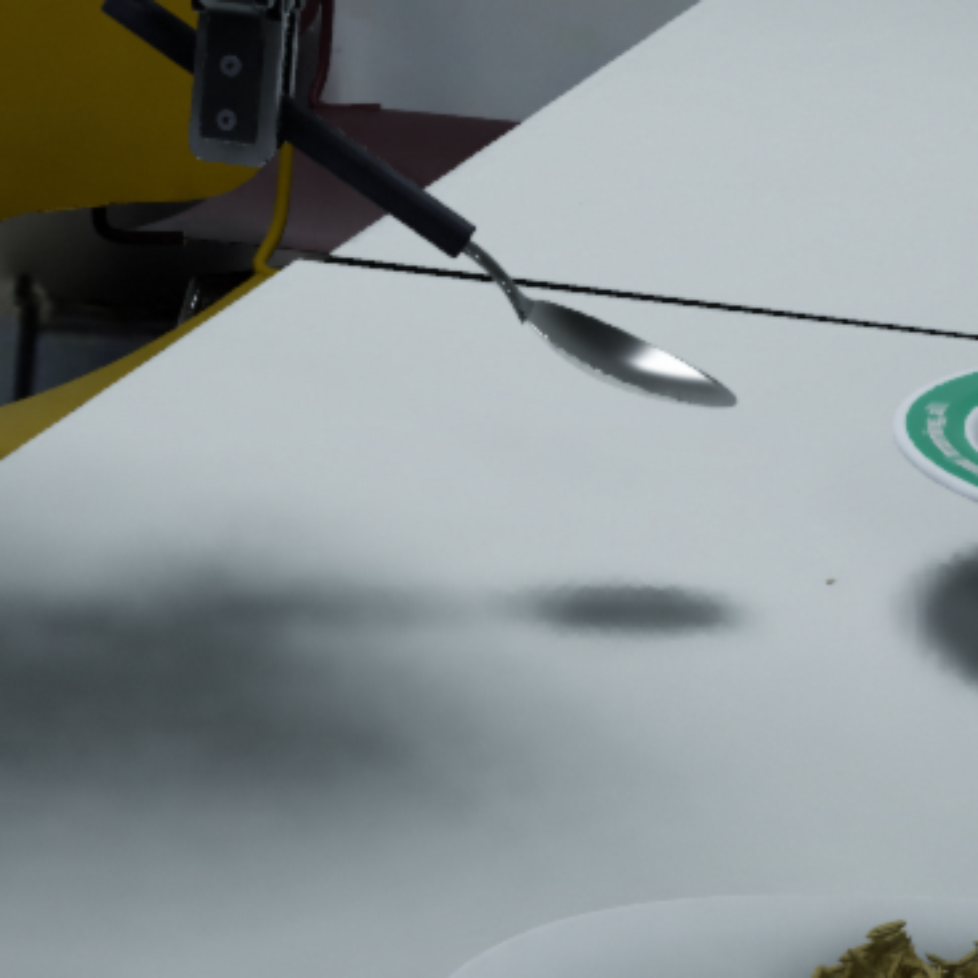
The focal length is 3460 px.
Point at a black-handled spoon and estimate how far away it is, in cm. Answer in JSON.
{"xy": [328, 150], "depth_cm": 88.4}
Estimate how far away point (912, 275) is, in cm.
123.6
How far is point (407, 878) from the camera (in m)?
0.73
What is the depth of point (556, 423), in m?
1.05
